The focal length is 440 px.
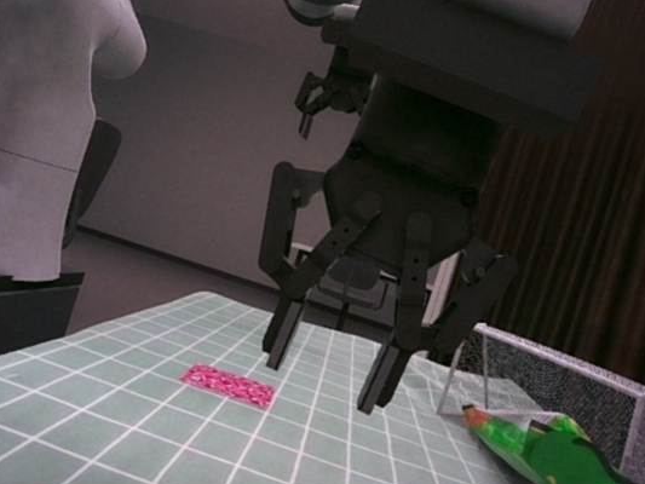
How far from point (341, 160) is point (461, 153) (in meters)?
0.061

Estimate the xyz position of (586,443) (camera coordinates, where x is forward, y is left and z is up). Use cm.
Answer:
(35.6, -21.1, -16.1)

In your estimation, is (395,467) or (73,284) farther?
(73,284)

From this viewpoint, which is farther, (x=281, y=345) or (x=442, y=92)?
(x=281, y=345)

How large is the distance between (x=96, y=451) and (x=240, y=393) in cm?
16.0

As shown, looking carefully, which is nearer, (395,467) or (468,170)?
(468,170)

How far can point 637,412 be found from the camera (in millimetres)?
378

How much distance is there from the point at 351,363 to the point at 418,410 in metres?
0.142

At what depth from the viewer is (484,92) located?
0.537ft

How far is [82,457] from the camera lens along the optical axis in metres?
0.263

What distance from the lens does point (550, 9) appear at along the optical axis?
151mm

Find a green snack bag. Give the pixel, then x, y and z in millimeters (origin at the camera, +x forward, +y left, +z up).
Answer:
(572, 454), at (364, -205, -173)

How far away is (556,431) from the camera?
1.170 feet

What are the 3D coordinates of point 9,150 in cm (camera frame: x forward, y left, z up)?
(50.1, 35.7, 10.4)

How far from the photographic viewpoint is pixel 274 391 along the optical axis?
452 millimetres

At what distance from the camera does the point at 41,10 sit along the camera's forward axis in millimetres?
453

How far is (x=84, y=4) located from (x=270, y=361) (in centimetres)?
47.2

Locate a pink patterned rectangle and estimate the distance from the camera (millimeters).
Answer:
(246, 386), 442 millimeters

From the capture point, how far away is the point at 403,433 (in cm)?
45.0
